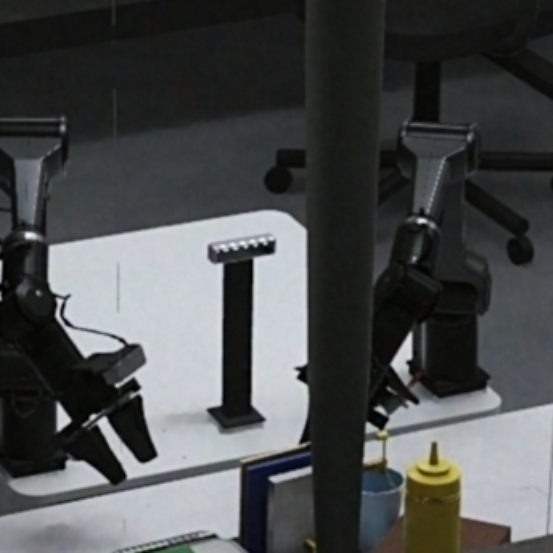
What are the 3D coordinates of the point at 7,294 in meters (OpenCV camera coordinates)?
(-0.318, 0.022, 4.007)

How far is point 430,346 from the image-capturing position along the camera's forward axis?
445.6 cm

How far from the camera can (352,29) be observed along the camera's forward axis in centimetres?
276.0

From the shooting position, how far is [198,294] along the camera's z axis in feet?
15.607

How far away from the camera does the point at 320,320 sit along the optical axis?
9.392ft

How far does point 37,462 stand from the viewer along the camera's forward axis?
13.905ft

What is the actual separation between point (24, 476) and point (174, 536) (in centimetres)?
24.9

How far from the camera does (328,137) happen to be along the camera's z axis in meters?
2.793

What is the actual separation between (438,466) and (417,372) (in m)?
0.815

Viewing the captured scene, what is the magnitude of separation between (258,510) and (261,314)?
0.729 metres

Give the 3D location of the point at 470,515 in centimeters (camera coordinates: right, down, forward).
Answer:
(23.7, 29.2, 415.5)

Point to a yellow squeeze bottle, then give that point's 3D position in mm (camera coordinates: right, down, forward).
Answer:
[442,544], at (181, 292, 3699)

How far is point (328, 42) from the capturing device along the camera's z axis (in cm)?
275.9

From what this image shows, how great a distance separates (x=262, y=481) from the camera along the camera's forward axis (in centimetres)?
399.5
